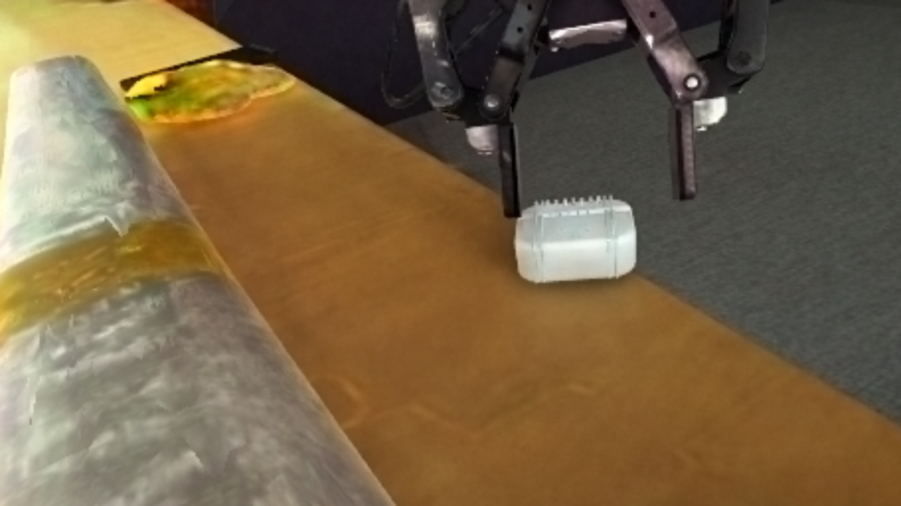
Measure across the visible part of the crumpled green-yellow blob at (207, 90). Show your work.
Physical size: about 13.1 cm
Opposite edges: (130, 108), (286, 72)
Size in pixels = sqrt((286 - 130)^2 + (108 - 72)^2) = 160 px
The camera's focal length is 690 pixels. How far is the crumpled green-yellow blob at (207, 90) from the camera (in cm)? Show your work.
Distance = focal length * physical size / size in pixels = 690 * 13.1 / 160 = 56.5 cm
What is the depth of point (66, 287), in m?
0.183
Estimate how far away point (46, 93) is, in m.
0.429
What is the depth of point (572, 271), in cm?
27.9
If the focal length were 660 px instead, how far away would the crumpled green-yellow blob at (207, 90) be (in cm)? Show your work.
Distance = focal length * physical size / size in pixels = 660 * 13.1 / 160 = 54.0 cm
